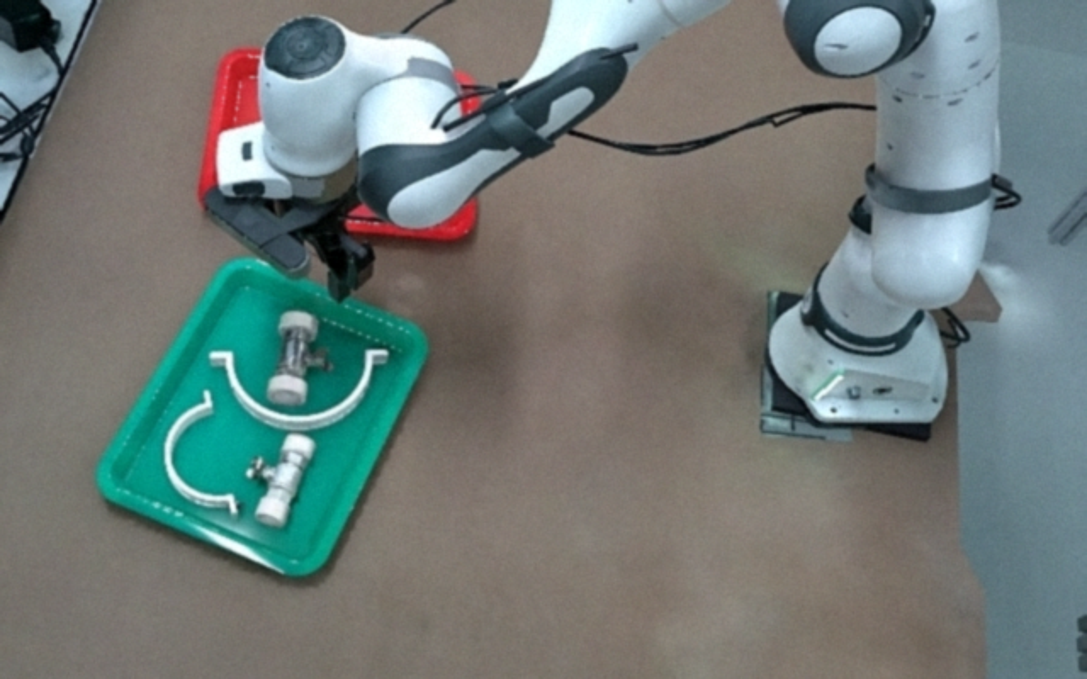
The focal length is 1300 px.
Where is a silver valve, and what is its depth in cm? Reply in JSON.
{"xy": [282, 384], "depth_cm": 145.4}
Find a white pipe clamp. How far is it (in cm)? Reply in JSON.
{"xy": [201, 499], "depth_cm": 141.0}
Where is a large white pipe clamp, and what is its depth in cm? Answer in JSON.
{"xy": [292, 423], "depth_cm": 146.2}
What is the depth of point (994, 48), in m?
1.135
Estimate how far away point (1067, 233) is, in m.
2.740
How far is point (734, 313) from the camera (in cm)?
165.3
